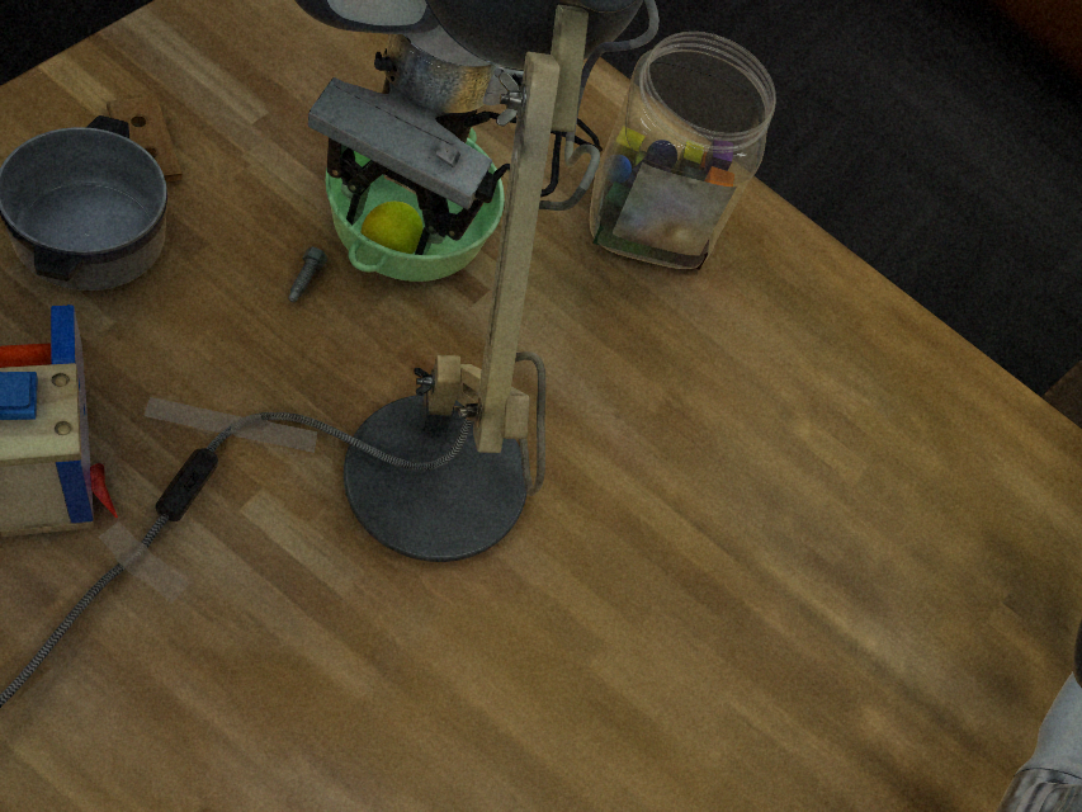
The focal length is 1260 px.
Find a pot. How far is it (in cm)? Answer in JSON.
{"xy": [72, 179], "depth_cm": 106.2}
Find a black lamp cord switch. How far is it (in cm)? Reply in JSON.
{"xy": [207, 461], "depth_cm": 96.3}
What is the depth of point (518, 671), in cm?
97.1
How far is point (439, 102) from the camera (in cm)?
95.1
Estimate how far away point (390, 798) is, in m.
0.899
